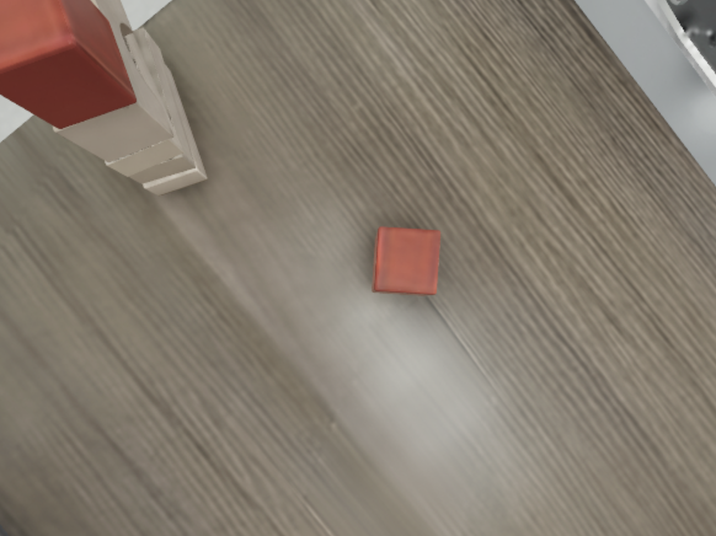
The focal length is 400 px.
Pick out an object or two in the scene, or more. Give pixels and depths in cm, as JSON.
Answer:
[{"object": "red cube", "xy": [25, 26], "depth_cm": 11.1}, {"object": "pale wooden block", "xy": [180, 180], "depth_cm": 20.6}]

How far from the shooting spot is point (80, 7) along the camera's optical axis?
0.12 m

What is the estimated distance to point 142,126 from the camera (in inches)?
6.15

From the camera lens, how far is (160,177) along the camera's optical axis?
0.20 metres

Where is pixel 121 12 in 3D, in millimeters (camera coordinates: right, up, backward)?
(-94, 96, -170)

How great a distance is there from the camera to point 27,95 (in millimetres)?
121

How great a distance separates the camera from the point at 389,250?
0.603ft

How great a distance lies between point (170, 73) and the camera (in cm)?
21.9

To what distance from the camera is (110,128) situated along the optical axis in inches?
5.91

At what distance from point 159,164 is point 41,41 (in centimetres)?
7.8

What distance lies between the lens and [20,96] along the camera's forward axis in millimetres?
120

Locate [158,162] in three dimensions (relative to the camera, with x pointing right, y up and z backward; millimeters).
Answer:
(-91, 44, -185)

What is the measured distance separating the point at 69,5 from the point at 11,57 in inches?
0.83
